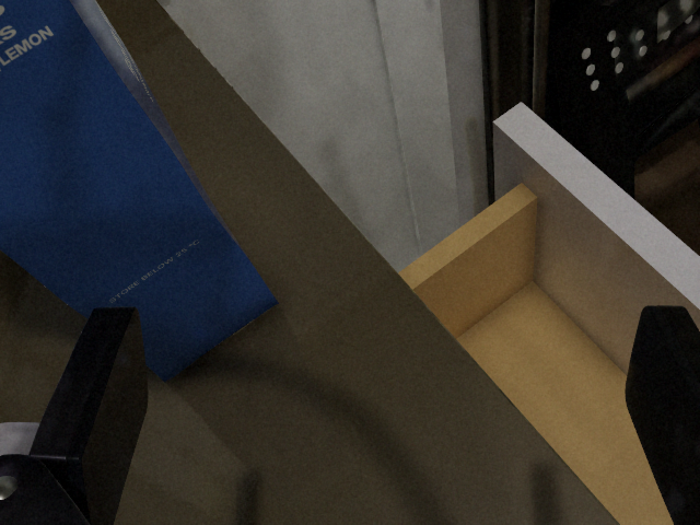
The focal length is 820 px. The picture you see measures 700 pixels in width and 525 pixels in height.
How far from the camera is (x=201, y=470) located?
30.7cm

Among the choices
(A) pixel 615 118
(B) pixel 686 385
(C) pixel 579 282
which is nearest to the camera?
(B) pixel 686 385

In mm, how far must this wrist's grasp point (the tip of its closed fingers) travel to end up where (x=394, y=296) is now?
170

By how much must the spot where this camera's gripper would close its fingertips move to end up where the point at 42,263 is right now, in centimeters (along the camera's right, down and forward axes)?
(-9.6, -0.8, 8.1)

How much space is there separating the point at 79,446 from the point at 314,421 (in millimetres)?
202

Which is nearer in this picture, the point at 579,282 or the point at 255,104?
the point at 579,282

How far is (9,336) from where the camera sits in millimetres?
349

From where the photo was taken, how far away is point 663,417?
131 millimetres

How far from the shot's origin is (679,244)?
1.192 feet

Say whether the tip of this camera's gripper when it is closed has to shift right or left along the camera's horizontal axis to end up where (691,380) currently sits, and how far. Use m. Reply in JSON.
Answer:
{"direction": "right", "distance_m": 0.044}

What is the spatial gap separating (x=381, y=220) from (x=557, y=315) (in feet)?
1.788

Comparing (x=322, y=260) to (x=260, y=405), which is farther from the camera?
(x=322, y=260)

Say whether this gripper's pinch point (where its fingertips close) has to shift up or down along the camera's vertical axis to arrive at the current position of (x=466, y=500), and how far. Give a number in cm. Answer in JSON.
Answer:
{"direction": "down", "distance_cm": 7.5}

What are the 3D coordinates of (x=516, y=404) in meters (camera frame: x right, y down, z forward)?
(0.096, 0.081, 0.472)

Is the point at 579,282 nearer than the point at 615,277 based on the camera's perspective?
No

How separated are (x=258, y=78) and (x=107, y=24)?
45.9 centimetres

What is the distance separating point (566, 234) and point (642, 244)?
0.057 m

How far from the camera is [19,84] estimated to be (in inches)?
7.65

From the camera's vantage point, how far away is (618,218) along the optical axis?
1.228 feet

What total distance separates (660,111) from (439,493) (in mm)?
1014

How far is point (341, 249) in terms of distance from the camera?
34.1 cm

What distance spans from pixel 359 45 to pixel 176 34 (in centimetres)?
37.5

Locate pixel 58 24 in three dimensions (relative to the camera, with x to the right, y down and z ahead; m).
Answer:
(-0.067, -0.055, 0.188)

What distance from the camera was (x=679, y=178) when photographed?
135.5 centimetres

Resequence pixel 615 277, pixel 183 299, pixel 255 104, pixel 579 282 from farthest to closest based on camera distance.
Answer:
pixel 255 104 > pixel 579 282 > pixel 615 277 > pixel 183 299

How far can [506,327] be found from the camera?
49.4 centimetres

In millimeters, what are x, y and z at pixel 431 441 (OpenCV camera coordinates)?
(30, 65, 298)
